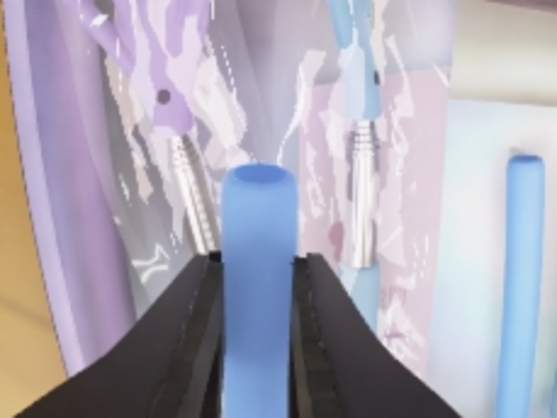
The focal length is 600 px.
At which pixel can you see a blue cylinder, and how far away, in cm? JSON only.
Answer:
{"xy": [529, 234], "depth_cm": 17.9}

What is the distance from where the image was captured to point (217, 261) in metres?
0.099

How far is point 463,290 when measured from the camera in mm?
200

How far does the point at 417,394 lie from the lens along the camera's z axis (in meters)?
0.057

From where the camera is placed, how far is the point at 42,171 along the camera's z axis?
5.72 inches

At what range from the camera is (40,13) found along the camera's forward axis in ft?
0.462

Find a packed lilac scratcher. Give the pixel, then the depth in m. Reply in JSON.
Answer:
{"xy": [149, 30], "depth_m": 0.132}

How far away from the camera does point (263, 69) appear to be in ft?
0.597

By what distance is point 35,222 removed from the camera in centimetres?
15.0
